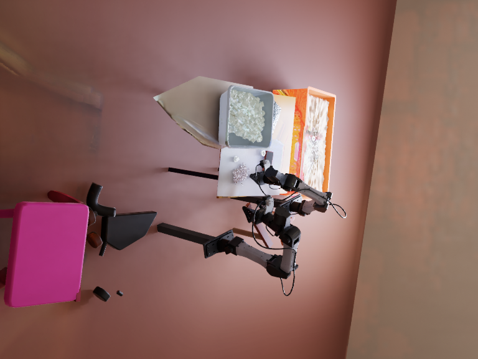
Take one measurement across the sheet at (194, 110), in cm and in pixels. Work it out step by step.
Physical span ≈ 29.6 cm
Edges: (185, 131), (210, 77)
Apparent span = √((210 - 185)² + (131 - 77)²) = 60 px
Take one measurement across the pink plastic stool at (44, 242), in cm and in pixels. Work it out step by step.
Physical span ≈ 39.7 cm
Edges: (44, 201), (44, 303)
Apparent span = 303 - 201 = 102 px
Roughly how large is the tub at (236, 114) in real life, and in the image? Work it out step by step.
Physical span ≈ 30.0 cm
Edges: (244, 148), (247, 87)
Apparent span = √((247 - 244)² + (148 - 87)²) = 61 px
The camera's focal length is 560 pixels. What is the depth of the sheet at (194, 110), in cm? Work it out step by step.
Distance = focal length · physical span / apparent span = 560 · 29.6 / 60 = 276.3 cm
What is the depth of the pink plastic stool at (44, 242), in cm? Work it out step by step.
Distance = focal length · physical span / apparent span = 560 · 39.7 / 102 = 218.0 cm
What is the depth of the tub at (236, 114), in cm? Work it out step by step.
Distance = focal length · physical span / apparent span = 560 · 30.0 / 61 = 275.4 cm
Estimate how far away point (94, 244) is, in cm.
279.9
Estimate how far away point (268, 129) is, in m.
2.886
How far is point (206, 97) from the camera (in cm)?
269.5
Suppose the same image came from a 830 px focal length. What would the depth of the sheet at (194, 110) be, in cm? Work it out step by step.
Distance = focal length · physical span / apparent span = 830 · 29.6 / 60 = 409.5 cm
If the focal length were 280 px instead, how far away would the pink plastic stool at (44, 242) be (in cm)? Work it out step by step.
Distance = focal length · physical span / apparent span = 280 · 39.7 / 102 = 109.0 cm
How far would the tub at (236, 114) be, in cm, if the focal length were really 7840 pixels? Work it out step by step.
Distance = focal length · physical span / apparent span = 7840 · 30.0 / 61 = 3855.7 cm
